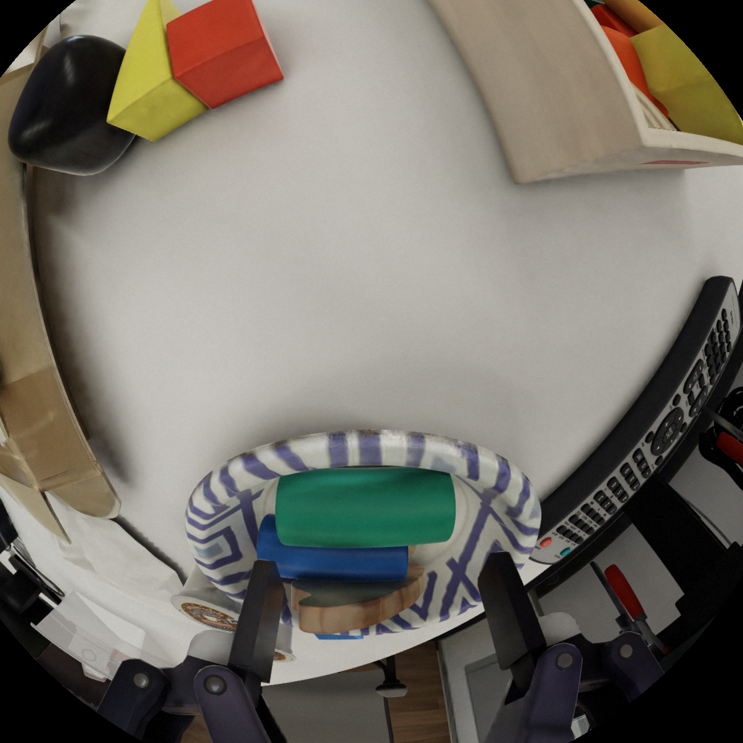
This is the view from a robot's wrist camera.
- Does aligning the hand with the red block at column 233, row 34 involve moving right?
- No.
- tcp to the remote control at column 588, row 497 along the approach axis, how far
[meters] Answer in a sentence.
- The forward distance from the fingertips along the approach axis to the remote control at column 588, row 497 is 0.024 meters.
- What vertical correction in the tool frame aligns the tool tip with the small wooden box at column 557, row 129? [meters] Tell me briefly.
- The gripper should go 0.134 meters up.
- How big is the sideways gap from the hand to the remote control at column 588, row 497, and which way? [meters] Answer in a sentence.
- Compared with the fingertips, the remote control at column 588, row 497 sits off to the side by 0.107 meters right.
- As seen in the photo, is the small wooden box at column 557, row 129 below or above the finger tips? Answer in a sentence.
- The small wooden box at column 557, row 129 appears above the finger tips in the photo.
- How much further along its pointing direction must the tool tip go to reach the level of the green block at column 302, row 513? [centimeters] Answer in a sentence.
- The remaining forward travel before the fingers are even with the green block at column 302, row 513 is 0.8 centimeters.
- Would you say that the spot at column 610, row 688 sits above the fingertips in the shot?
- No.
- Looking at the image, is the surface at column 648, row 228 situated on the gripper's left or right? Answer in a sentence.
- With the gripper as reference, the surface at column 648, row 228 sits to the right.
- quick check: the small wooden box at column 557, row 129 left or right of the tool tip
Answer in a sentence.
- The small wooden box at column 557, row 129 lies to the gripper's right.
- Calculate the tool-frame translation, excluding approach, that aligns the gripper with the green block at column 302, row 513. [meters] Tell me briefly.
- Shift 0.027 meters left and 0.018 meters up.
